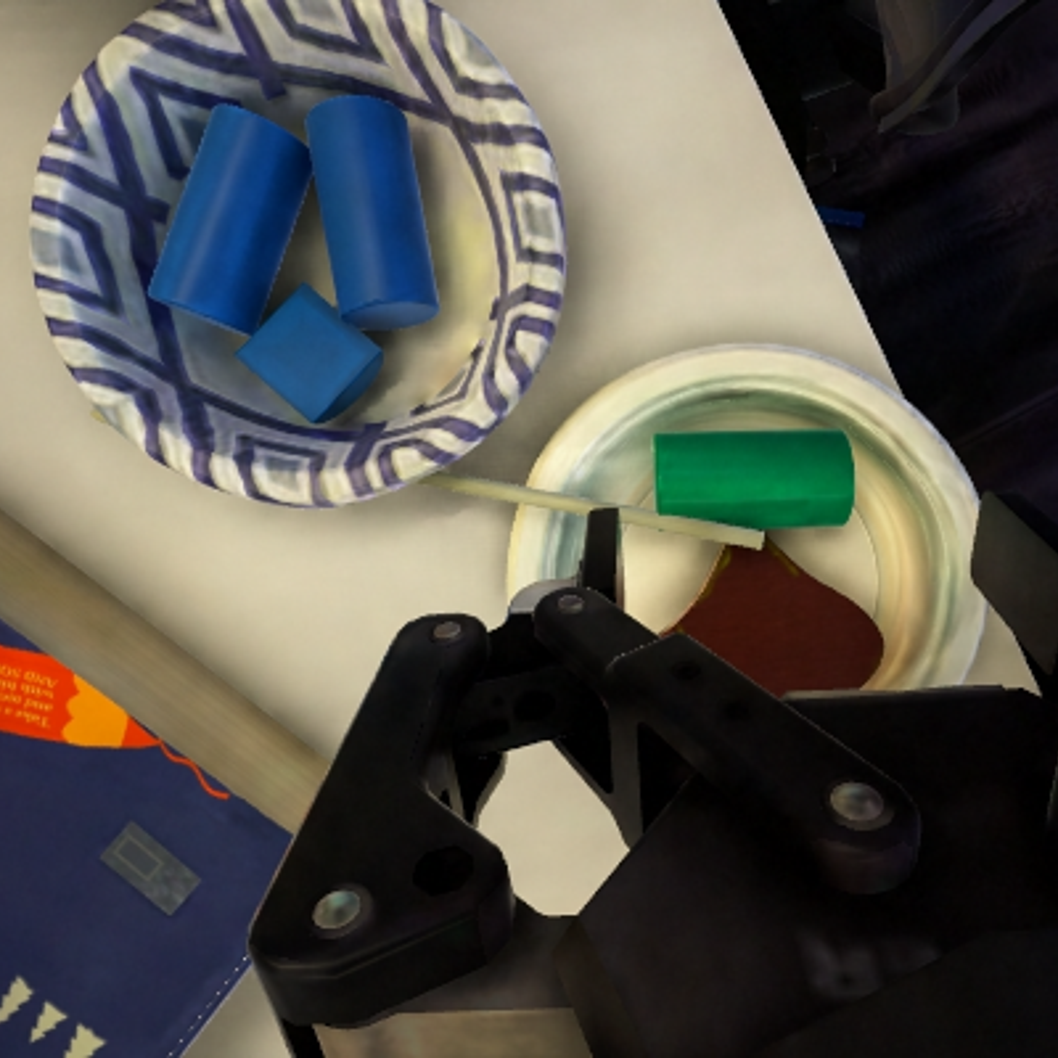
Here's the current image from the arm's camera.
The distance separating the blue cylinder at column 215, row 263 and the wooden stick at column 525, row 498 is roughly 11 centimetres.
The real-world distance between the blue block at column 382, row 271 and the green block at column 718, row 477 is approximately 11 centimetres.
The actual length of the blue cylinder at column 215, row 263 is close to 6 centimetres.
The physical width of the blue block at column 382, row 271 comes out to 3 centimetres.
